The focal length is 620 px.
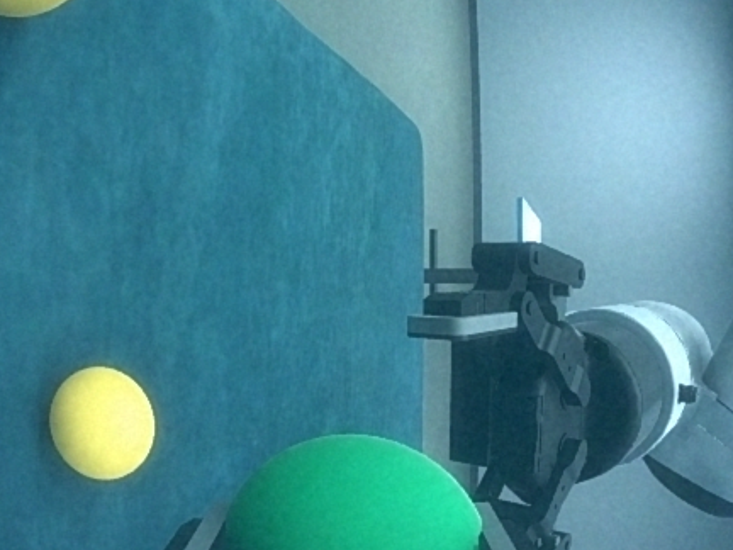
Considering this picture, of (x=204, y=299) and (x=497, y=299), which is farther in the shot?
(x=204, y=299)

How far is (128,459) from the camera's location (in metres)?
0.24

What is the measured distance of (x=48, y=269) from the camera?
25.7cm

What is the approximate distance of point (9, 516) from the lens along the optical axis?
0.22 m

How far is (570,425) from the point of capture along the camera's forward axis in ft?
0.83

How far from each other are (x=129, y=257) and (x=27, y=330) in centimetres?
7.9

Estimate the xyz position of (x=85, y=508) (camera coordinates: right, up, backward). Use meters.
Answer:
(-0.140, -0.113, -0.270)

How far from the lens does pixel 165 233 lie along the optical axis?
34.2cm

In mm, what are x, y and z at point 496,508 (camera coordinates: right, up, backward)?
(52, -94, -234)

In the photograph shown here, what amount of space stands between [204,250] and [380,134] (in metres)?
0.39

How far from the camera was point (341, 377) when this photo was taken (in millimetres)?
605

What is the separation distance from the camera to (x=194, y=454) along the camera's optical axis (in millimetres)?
364

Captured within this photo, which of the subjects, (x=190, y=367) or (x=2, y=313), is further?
(x=190, y=367)

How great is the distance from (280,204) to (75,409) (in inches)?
10.83

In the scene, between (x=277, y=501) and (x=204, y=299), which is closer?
(x=277, y=501)

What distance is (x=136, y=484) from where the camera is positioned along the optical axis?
1.015 feet

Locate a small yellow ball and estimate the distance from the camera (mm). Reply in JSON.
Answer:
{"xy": [104, 447], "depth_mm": 234}

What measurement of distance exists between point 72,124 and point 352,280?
0.39m
